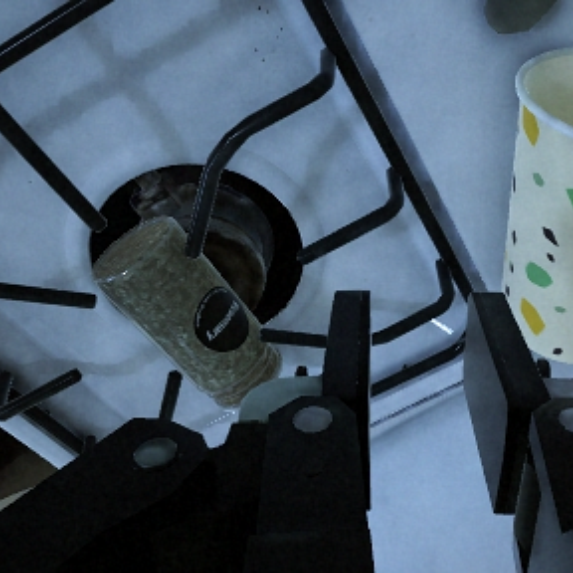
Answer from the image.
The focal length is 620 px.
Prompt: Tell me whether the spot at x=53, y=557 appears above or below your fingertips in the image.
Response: In the image, the spot at x=53, y=557 is below the fingertips.

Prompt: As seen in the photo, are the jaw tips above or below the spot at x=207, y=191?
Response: In the photo, the jaw tips are below the spot at x=207, y=191.

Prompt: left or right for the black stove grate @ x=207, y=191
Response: The black stove grate @ x=207, y=191? left.

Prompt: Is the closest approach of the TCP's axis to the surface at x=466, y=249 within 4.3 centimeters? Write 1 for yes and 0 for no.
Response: 0

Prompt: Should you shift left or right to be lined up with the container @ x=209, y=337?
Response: Left, no doubt.

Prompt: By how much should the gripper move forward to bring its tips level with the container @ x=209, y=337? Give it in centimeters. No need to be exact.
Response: Close to 12 centimeters.

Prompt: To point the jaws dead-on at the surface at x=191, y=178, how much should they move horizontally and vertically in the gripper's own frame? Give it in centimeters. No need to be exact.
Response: Move 11 centimeters to the left and 3 centimeters down.

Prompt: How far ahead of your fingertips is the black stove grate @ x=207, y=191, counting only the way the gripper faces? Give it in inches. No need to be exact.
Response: The black stove grate @ x=207, y=191 is 5 inches ahead.

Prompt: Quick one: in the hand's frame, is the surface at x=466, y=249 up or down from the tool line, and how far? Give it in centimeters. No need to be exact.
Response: The TCP, moving up or down in the gripper's own frame to center on the surface at x=466, y=249, needs to go 5 centimeters down.

